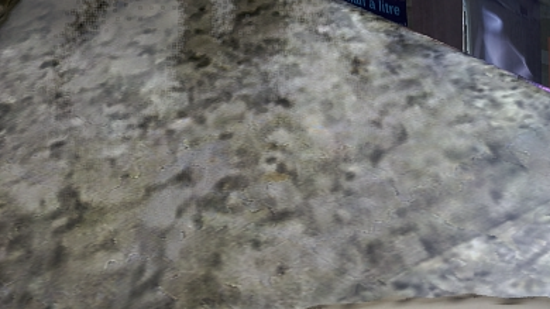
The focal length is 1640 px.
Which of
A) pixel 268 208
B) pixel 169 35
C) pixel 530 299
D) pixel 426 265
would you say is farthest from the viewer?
pixel 169 35

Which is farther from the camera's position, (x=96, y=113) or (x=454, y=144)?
(x=96, y=113)

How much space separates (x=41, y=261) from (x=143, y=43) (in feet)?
0.55

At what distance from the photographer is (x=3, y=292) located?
1.843 ft

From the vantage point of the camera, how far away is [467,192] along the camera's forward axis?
585 mm

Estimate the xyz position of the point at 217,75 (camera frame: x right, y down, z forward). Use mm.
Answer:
(-24, -33, 685)

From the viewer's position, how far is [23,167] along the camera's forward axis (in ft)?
2.08

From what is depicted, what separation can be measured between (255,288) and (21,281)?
8.2cm

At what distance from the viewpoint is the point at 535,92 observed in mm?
644

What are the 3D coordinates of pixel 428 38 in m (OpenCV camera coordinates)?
(0.065, -0.049, 0.696)

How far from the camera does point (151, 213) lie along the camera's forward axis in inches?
23.45

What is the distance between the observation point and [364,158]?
613 millimetres

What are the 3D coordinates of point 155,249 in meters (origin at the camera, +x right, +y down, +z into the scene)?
(-0.041, 0.033, 0.575)

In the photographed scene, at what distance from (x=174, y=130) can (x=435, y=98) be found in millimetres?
104

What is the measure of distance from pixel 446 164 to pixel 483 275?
0.07 metres

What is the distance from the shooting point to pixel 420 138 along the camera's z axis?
62.2cm

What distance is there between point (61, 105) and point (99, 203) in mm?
84

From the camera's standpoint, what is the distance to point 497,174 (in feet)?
1.95

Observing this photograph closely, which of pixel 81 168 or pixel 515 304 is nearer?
pixel 515 304

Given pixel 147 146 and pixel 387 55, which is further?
pixel 387 55

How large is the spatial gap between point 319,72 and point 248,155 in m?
0.07

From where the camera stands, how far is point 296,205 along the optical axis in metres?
0.59

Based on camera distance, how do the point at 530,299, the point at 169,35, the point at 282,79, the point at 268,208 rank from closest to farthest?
1. the point at 530,299
2. the point at 268,208
3. the point at 282,79
4. the point at 169,35
